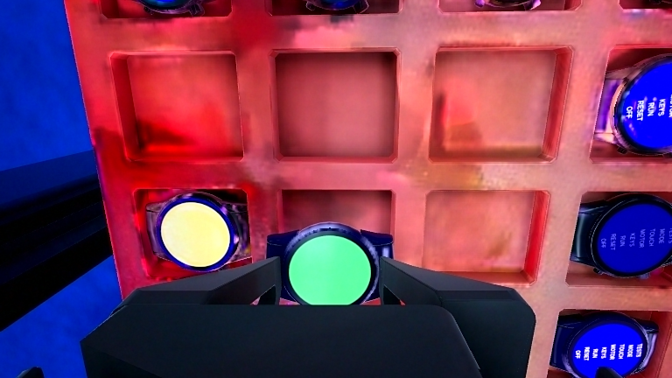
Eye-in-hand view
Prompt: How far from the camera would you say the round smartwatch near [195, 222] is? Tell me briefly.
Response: It's about 17.1 cm away.

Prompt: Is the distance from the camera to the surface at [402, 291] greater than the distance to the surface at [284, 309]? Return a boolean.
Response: true

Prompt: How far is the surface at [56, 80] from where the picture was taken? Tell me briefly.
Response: Roughly 91.3 cm.

